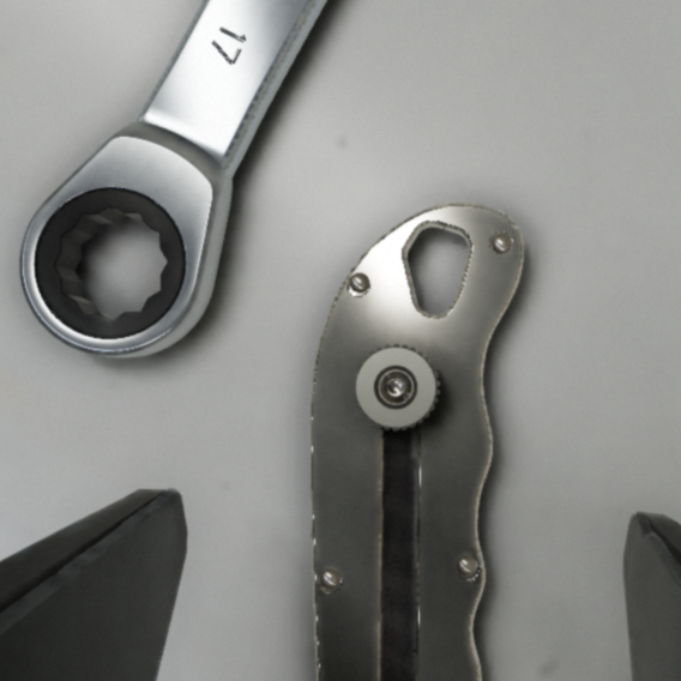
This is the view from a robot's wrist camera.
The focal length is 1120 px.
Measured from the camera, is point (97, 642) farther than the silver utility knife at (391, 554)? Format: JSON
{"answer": false}
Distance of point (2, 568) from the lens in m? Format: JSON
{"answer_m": 0.112}
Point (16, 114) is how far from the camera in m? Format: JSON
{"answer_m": 0.212}
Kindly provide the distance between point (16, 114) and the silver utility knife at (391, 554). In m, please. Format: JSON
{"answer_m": 0.106}
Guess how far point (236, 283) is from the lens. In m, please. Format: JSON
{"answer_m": 0.206}
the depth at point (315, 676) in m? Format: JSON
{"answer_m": 0.202}
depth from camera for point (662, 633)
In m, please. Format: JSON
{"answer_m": 0.122}
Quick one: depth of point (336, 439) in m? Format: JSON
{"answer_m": 0.196}
